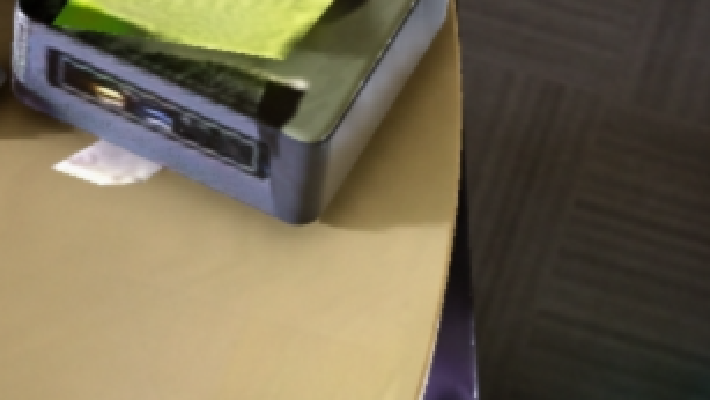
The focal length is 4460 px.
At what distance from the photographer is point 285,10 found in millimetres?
1474

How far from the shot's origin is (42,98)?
1.50m

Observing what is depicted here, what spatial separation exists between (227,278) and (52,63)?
0.09 meters

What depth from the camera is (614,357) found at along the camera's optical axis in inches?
92.88

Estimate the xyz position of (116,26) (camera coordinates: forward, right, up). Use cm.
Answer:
(146.2, -7.8, 5.7)

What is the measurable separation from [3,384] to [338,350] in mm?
110

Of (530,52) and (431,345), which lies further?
(530,52)

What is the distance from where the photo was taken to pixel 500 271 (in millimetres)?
2386

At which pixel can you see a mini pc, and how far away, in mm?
(218,56), 1465 mm

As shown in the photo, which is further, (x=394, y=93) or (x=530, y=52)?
(x=530, y=52)

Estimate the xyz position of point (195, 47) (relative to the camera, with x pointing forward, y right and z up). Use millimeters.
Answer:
(1466, -52, 50)

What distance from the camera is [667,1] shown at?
2.51 meters

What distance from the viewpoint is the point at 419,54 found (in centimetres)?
152.6

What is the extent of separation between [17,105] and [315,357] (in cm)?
14.1

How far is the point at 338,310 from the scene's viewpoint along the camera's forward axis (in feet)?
4.82

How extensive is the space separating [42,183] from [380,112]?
11.6 cm

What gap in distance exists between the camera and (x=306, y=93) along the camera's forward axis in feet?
4.79

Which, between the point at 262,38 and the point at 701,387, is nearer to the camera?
the point at 262,38
